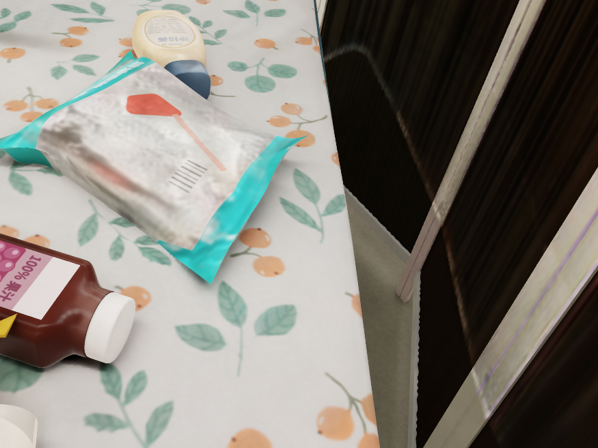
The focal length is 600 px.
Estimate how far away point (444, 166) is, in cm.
117.7
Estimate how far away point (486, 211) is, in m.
0.933
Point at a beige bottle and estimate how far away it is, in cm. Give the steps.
Location: (175, 42)
Edges: (131, 37), (202, 40)
Span in the image = √((202 − 131)² + (40 − 37)²) = 71 px
Actual span ≈ 7.3 cm
Depth = focal length × actual span / span in the image = 600 × 7.3 / 71 = 61.7 cm
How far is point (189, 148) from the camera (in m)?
0.484
